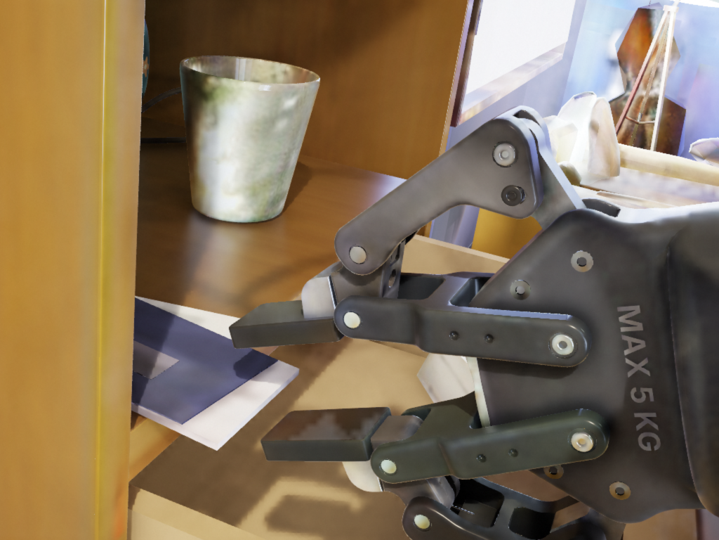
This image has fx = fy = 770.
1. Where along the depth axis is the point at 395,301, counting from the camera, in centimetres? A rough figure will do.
20 centimeters.
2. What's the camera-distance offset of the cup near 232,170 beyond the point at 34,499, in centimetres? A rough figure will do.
16 centimeters.
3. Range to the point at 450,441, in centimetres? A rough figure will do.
20 centimeters.
